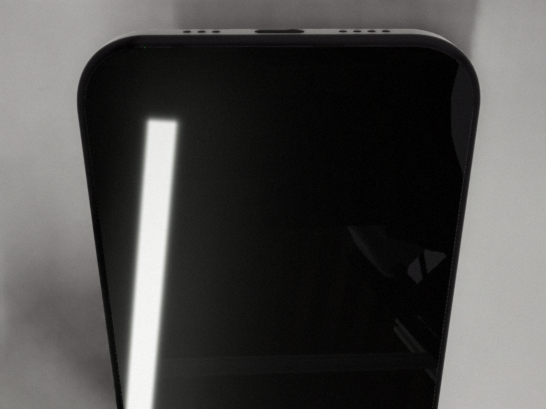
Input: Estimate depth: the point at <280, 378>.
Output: Roughly 13.9 centimetres
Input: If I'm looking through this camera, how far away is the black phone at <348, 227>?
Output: Roughly 12.4 centimetres
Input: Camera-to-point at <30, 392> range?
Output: Roughly 24.4 centimetres
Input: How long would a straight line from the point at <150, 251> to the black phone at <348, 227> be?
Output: Roughly 3.9 centimetres
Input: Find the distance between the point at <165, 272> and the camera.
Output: Roughly 12.7 centimetres
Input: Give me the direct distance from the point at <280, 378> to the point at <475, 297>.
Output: Roughly 7.1 centimetres
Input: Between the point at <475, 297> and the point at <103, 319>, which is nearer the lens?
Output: The point at <475, 297>
